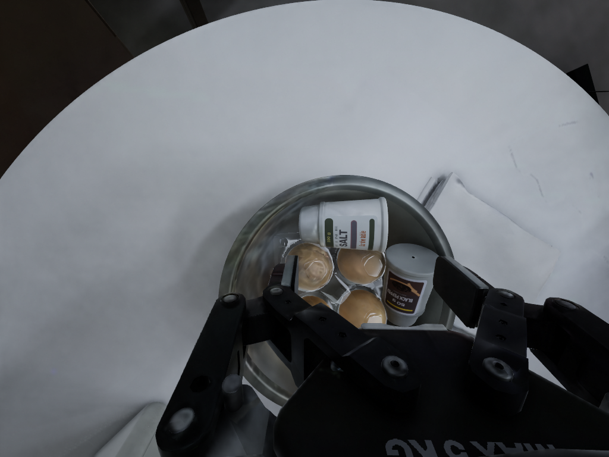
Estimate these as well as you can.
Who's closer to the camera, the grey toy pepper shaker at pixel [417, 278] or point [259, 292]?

The grey toy pepper shaker at pixel [417, 278]

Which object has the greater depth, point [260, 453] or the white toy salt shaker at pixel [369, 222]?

The white toy salt shaker at pixel [369, 222]

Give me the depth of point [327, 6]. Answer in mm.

258 mm

